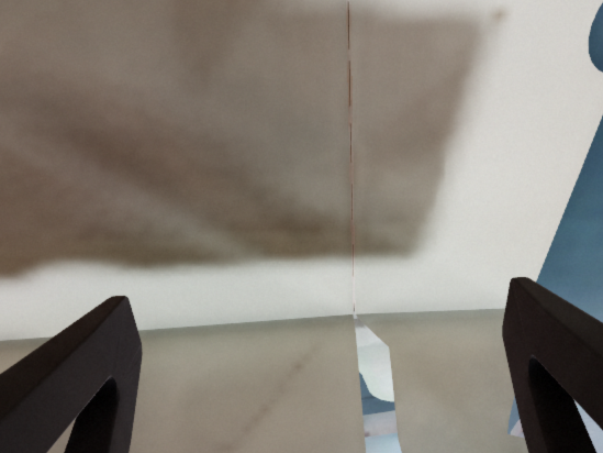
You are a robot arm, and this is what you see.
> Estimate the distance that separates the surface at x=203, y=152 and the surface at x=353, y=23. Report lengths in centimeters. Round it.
4
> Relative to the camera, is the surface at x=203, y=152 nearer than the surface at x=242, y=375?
Yes
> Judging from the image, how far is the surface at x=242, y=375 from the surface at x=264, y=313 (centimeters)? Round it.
2
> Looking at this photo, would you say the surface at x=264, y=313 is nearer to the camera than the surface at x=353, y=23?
No
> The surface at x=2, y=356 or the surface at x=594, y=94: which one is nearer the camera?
surface at x=594, y=94
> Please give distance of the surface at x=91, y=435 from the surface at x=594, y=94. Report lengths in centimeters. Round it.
11
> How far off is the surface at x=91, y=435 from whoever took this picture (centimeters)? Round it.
10
